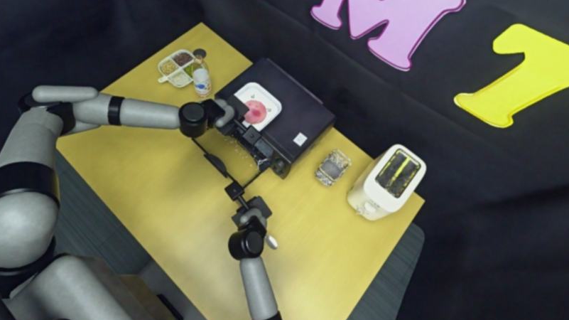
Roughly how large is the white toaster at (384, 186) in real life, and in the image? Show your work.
Real size ≈ 26.2 cm
Edge pixels: (362, 214), (411, 152)
Apparent size = √((411 - 362)² + (214 - 152)²) = 79 px
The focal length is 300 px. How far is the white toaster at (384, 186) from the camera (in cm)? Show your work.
Depth = focal length · real size / apparent size = 300 · 26.2 / 79 = 99.5 cm
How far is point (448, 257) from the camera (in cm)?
144.8
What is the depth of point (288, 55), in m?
1.262
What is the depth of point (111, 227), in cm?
167.0
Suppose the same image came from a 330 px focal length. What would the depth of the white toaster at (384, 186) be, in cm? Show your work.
Depth = focal length · real size / apparent size = 330 · 26.2 / 79 = 109.4 cm
